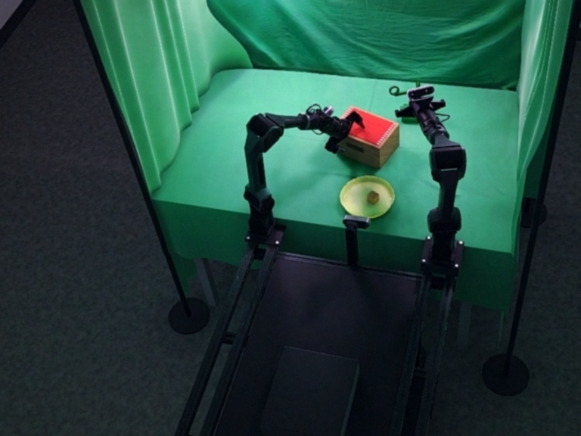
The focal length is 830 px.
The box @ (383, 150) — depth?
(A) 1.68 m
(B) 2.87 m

(B) 2.87 m

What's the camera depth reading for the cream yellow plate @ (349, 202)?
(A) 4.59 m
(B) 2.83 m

(B) 2.83 m

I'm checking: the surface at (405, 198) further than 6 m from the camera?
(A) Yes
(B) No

(B) No

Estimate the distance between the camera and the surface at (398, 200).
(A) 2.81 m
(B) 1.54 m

(A) 2.81 m

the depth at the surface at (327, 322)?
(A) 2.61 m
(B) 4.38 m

(A) 2.61 m

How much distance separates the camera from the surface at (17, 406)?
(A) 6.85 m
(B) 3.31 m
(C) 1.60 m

(B) 3.31 m

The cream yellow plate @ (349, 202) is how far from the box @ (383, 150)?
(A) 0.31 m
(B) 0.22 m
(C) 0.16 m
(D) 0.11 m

(B) 0.22 m

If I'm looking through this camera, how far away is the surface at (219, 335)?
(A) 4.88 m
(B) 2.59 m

(B) 2.59 m

